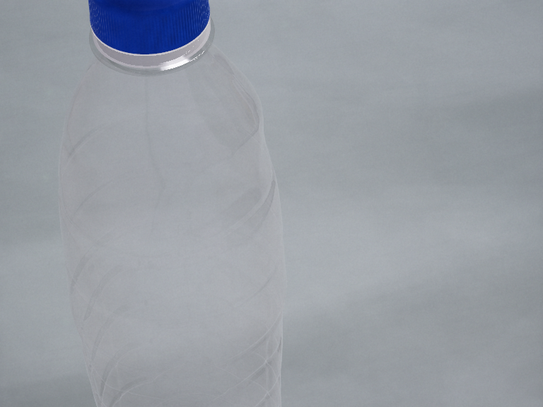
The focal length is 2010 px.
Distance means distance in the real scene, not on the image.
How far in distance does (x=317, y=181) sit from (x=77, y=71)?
0.366 ft

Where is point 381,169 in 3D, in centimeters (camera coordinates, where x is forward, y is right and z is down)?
(74.3, 4.1, -1.2)

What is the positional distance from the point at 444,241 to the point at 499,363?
0.189 feet

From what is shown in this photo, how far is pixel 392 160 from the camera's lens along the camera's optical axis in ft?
2.448

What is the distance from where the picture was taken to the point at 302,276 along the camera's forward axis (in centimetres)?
71.1

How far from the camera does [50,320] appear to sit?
703 millimetres

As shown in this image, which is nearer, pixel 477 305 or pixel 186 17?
pixel 186 17

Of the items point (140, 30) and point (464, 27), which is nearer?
point (140, 30)

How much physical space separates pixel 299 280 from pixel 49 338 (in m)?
0.090

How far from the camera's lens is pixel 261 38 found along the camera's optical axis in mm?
793

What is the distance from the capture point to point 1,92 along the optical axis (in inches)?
30.68

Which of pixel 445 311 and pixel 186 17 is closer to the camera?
pixel 186 17

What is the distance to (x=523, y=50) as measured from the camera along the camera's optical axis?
782 millimetres

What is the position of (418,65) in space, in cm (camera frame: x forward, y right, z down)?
(77.9, 5.7, -5.4)

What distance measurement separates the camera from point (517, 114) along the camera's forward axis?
759 millimetres

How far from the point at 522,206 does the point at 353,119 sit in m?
0.076

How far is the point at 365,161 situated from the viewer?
2.450 ft

